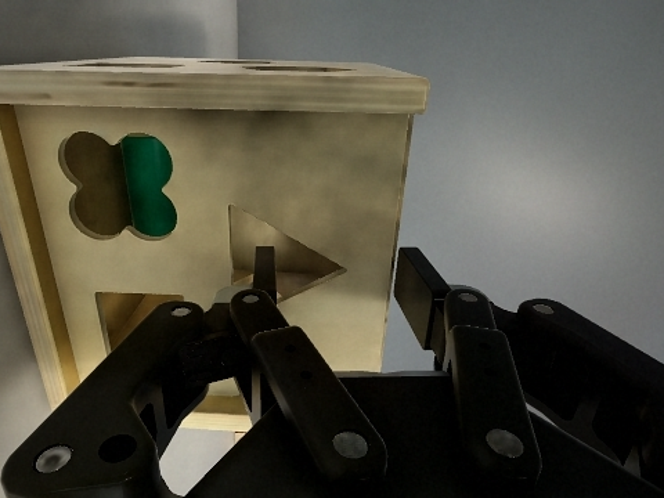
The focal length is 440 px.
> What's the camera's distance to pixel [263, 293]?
12.1 centimetres.
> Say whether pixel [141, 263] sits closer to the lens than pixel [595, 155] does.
Yep.
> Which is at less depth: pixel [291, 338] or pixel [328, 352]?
Pixel [291, 338].
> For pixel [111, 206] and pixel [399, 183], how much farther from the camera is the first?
5.2 centimetres.
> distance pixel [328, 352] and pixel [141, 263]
8.2 centimetres.
